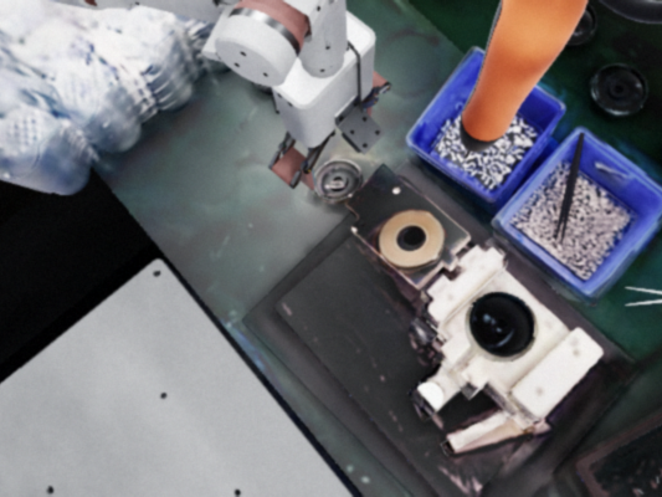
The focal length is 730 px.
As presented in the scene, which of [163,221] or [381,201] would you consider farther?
[163,221]

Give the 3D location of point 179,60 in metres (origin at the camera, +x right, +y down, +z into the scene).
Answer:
(-0.173, -0.215, 0.834)

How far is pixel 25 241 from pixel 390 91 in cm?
73.6

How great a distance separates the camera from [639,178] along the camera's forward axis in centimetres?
76.3

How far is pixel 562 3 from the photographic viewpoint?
1.139ft

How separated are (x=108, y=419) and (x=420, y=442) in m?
0.590

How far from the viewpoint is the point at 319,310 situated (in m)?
0.780

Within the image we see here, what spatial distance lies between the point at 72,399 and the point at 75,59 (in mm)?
580

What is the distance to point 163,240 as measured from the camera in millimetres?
835

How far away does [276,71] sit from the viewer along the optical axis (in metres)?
0.418

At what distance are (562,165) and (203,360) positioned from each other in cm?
62.4

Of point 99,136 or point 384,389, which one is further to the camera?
point 99,136

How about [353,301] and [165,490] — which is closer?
[353,301]

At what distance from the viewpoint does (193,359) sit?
1149 mm

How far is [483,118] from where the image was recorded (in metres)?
0.481

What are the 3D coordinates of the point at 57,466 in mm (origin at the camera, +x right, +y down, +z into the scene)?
(-419, 334, 1116)

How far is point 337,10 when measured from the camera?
481mm
